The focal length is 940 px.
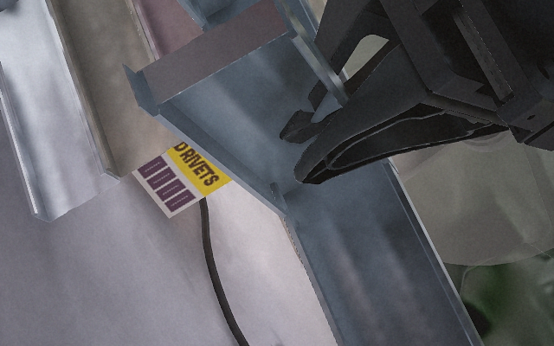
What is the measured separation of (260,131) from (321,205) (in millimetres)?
61

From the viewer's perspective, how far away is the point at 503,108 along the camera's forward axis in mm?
260

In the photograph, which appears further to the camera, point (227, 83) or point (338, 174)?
point (338, 174)

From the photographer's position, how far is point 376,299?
0.363 meters

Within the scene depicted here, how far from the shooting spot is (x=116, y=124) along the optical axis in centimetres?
51.0

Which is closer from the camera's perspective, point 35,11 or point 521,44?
point 521,44

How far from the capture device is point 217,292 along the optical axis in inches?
26.96

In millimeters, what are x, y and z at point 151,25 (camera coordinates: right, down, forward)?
(-69, -81, 518)

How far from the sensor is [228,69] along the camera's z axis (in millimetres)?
293

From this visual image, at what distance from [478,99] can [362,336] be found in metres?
0.113

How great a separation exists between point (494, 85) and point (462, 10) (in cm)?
2.6

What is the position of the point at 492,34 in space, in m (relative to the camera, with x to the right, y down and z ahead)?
(0.060, -0.039, 0.264)

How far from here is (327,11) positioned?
12.26 inches

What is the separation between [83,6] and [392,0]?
298 mm

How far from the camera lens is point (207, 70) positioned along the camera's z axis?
26.8cm

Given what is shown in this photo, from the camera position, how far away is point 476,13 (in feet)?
0.878

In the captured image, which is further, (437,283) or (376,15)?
(437,283)

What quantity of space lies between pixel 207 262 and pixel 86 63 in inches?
8.69

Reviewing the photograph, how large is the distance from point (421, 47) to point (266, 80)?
0.056m

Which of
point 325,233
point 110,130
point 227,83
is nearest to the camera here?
point 227,83

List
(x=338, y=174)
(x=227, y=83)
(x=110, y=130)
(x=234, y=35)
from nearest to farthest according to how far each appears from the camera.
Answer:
1. (x=234, y=35)
2. (x=227, y=83)
3. (x=338, y=174)
4. (x=110, y=130)

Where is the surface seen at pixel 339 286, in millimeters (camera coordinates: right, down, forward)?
(25, 45, 371)

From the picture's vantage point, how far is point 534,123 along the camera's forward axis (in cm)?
26.9
